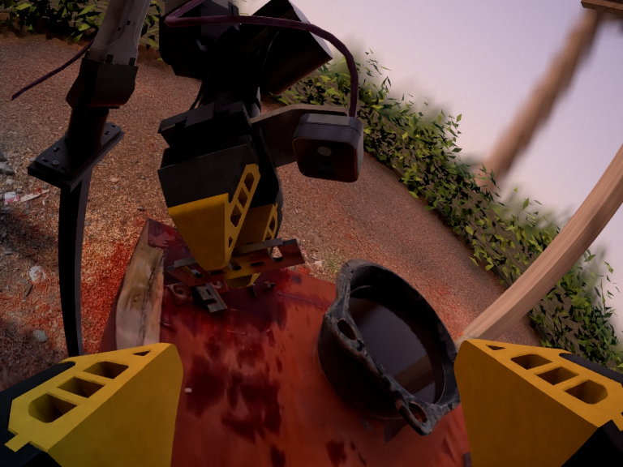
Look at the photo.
The distance from the camera to the slotted metal plate near [202, 293] is 0.324 metres.
distance from the surface at [436, 438] to the slotted metal plate near [202, 293] is roughly 0.400 metres
The round tub near [412, 372] has a depth from the camera of 0.343 metres.
Comparing how far the surface at [436, 438] and the surface at [136, 354] are from the camera, the nearer is the surface at [136, 354].
In the real scene, the round tub near [412, 372] and the surface at [64, 152] are separated by 0.575 metres, point to point.
The camera is separated from the surface at [218, 141] by 0.169 metres.
The surface at [136, 354] and the surface at [238, 139] sit about 0.131 metres from each other.
The surface at [64, 152] appears at a camera distance of 0.314 metres.
